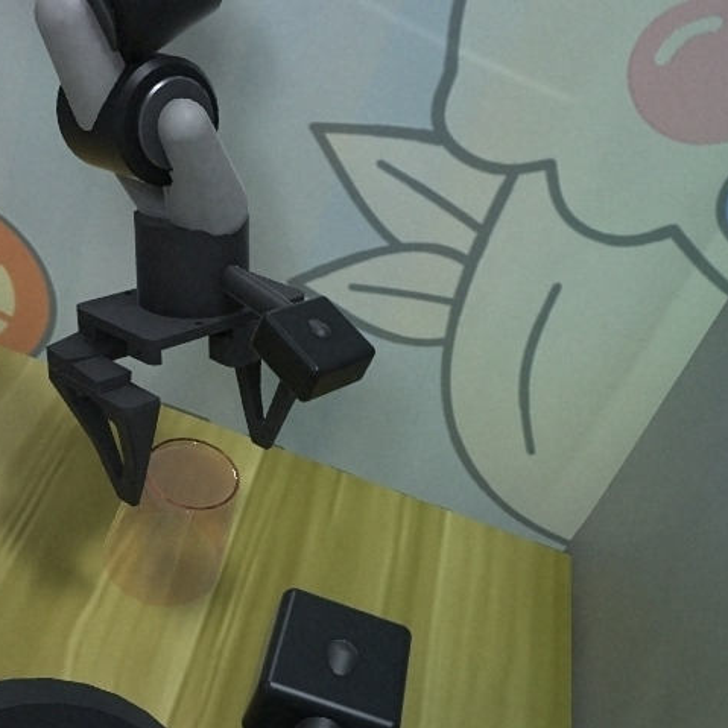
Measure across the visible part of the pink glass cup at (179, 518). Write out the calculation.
Physical span ≈ 9.8 cm
Opposite edges: (143, 603), (211, 444)
Span in pixels = √((211 − 143)² + (603 − 444)²) = 173 px
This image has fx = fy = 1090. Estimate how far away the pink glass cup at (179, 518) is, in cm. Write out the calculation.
Depth = focal length × physical span / span in pixels = 1090 × 9.8 / 173 = 61.7 cm
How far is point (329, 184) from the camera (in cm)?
65.6
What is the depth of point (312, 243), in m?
0.682
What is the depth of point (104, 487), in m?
0.681
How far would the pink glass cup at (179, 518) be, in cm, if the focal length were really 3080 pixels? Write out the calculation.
Depth = focal length × physical span / span in pixels = 3080 × 9.8 / 173 = 174.5 cm
